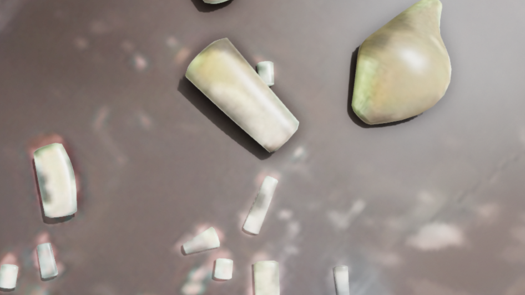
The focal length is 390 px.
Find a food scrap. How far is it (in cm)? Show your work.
Position in the image: (407, 66)
Endpoints: (391, 19), (406, 118)
Span in the image = sqrt((406 - 391)**2 + (118 - 19)**2) = 100 px
Real span ~ 2.9 cm
Depth = focal length * real span / span in the image = 390 * 2.9 / 100 = 11.3 cm
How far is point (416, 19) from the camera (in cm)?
11.0
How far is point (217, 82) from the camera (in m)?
0.105
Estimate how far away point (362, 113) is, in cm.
10.9
